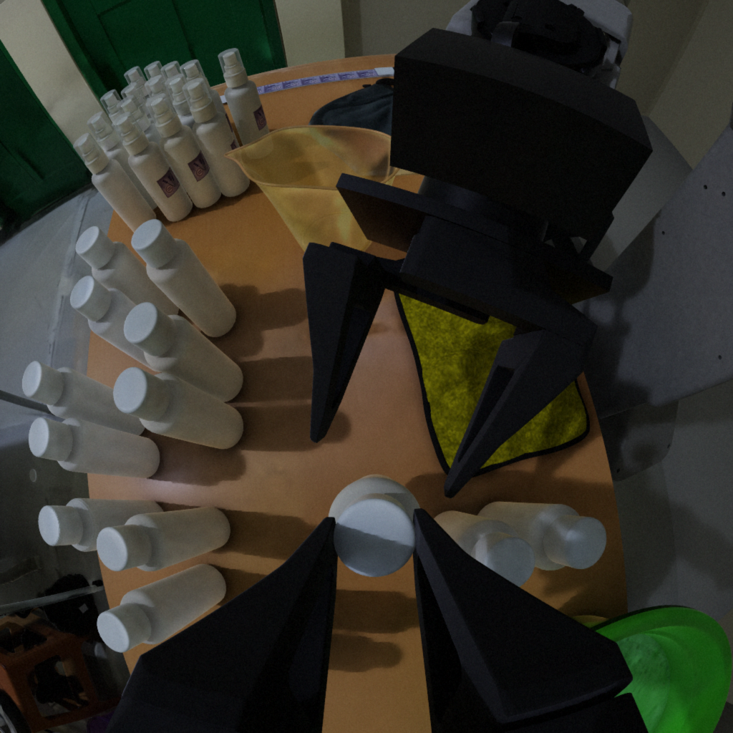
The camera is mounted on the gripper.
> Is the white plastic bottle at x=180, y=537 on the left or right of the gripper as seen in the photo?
Left.
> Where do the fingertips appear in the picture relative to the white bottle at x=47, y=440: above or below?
Below.
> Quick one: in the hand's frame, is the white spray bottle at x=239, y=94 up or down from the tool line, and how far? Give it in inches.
Up 10.6 inches.
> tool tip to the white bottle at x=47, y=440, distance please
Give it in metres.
0.204 metres.
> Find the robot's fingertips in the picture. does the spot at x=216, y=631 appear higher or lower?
Lower.
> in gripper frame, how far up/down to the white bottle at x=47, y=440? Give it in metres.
Down 0.010 metres.
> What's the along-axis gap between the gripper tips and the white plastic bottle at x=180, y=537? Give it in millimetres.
57 millimetres.
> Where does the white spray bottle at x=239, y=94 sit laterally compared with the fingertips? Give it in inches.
Left 5.6 inches.
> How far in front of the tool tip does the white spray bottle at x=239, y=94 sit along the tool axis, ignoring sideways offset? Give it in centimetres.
28.1 centimetres.
